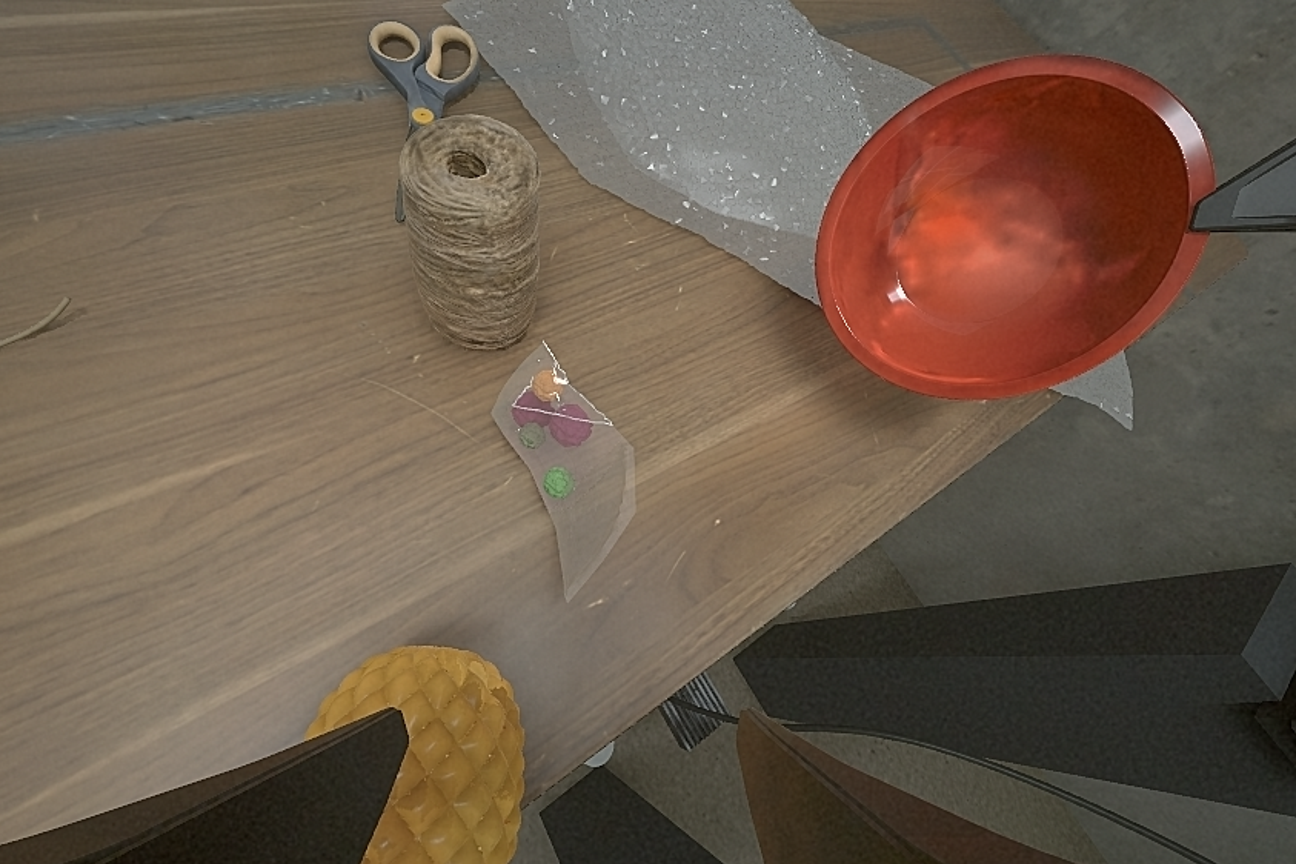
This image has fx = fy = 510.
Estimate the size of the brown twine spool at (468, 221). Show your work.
Actual size ≈ 11.9 cm
Edges: (468, 113), (468, 347)
Size in the image = 347 − 113 = 234 px
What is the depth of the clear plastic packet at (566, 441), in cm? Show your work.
Actual size ≈ 10.9 cm
Edges: (531, 353), (610, 550)
Size in the image = √((610 − 531)² + (550 − 353)²) = 212 px
Distance from the camera = focal length × actual size ÷ size in the image = 510 × 10.9 ÷ 212 = 26.2 cm
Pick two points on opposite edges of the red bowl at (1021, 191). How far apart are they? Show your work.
Actual size ≈ 16.2 cm
Edges: (943, 83), (1087, 370)
Size in the image = √((1087 − 943)² + (370 − 83)²) = 321 px
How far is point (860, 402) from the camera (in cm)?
38.5
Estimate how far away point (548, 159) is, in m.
0.40
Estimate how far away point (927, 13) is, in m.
0.69
